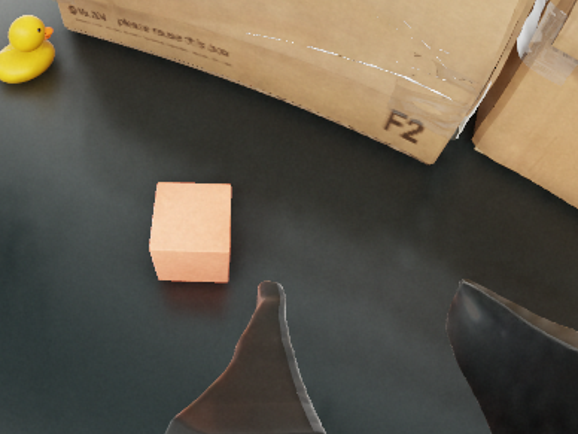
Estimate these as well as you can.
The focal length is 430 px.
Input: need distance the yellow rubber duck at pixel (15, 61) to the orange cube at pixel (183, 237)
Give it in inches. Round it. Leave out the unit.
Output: 8
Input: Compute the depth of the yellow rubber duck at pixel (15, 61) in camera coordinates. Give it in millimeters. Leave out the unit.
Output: 249
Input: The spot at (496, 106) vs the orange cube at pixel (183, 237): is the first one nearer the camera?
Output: nope
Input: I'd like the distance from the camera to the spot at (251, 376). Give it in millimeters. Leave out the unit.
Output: 70
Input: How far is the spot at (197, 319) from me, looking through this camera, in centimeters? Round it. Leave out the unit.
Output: 20
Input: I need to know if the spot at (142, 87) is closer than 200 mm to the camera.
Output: nope
